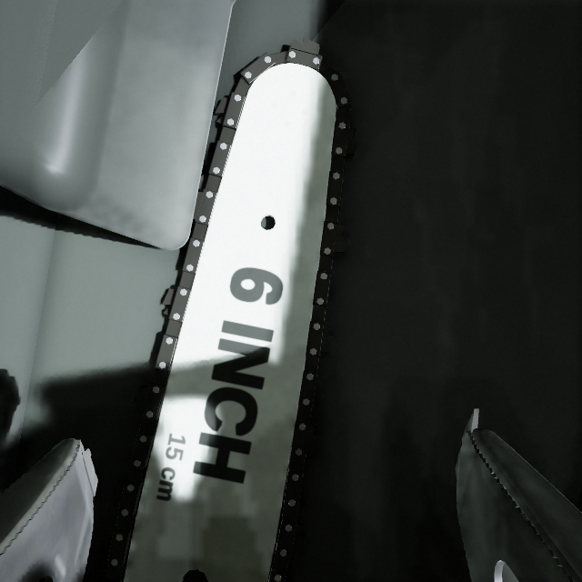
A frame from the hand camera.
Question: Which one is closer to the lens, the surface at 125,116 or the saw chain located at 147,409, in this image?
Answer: surface at 125,116

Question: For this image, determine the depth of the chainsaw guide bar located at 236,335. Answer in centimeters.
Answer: 14.1

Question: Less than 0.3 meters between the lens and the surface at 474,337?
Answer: yep

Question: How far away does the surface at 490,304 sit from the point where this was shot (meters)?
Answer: 0.144

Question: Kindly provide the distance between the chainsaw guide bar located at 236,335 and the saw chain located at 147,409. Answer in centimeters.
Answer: 3.0

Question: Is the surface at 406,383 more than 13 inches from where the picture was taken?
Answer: nope

